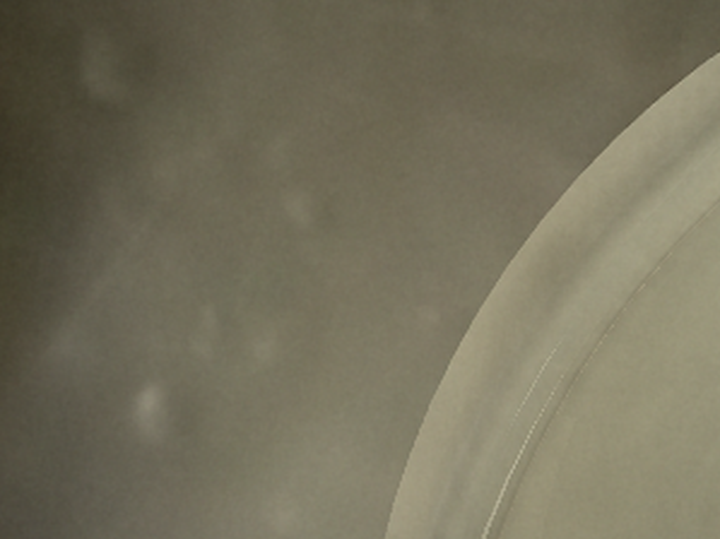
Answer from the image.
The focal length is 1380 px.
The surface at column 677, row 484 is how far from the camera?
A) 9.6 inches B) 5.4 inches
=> B
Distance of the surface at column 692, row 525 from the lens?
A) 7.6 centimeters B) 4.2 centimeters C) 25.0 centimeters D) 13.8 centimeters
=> D
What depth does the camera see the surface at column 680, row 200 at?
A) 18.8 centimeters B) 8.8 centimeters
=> B
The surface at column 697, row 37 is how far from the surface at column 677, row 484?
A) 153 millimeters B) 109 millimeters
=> B
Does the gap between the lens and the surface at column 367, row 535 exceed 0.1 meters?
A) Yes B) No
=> A
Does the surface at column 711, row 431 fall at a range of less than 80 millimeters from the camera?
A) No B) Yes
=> A
